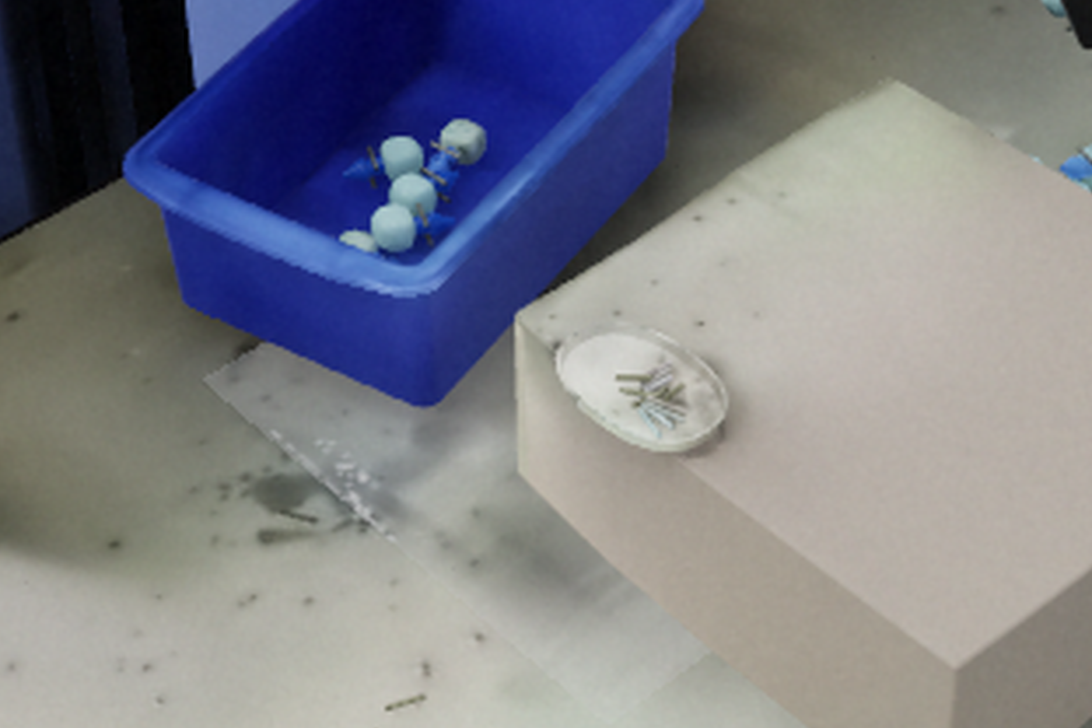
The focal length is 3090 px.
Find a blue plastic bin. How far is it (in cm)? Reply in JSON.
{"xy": [477, 50], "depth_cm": 92.9}
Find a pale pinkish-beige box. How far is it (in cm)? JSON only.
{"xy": [1041, 456], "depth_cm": 71.6}
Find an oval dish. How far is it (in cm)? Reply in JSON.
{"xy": [607, 341], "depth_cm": 75.4}
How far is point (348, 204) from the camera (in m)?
0.89
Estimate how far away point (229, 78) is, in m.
0.85
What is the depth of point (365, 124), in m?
0.92
